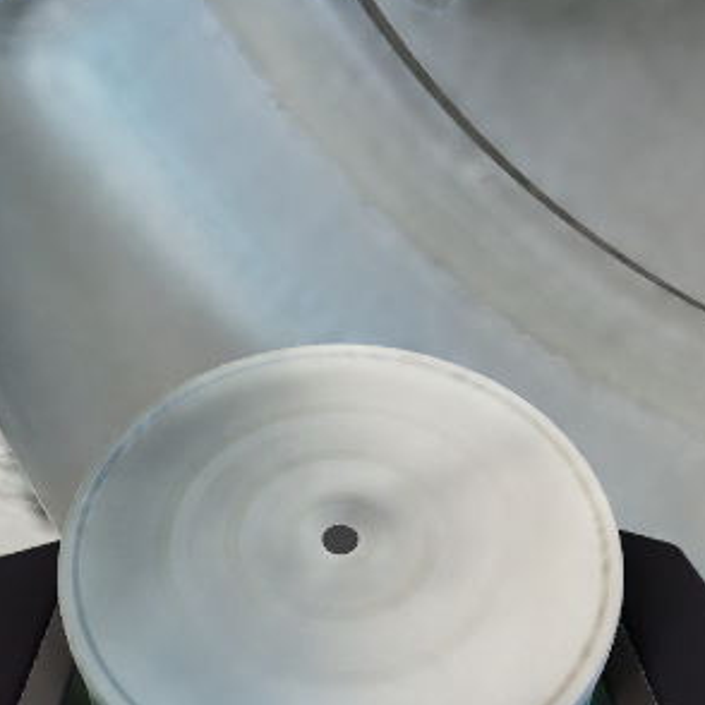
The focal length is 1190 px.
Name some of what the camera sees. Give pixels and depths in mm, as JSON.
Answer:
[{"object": "green can", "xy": [432, 653], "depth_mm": 85}]

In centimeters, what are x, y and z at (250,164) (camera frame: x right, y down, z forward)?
(-1.5, -2.7, 16.9)

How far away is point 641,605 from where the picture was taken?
98mm

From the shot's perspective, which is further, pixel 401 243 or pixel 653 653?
pixel 401 243

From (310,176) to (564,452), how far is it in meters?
0.087

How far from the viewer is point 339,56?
16.6 centimetres

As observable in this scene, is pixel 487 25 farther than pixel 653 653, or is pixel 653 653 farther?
pixel 487 25

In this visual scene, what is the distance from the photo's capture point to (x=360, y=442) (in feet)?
0.327

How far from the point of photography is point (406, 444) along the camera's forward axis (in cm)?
10.0

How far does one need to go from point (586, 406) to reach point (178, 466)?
0.329 feet

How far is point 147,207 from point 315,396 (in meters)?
0.067

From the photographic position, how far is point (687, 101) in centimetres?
19.8

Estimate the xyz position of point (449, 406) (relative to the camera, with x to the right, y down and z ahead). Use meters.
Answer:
(0.008, 0.005, 0.103)

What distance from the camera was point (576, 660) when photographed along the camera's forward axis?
0.278 ft

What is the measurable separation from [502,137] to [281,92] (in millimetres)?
35

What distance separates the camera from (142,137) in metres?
0.158

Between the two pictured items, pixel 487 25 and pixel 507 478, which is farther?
pixel 487 25

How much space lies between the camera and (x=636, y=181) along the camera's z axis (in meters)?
0.189
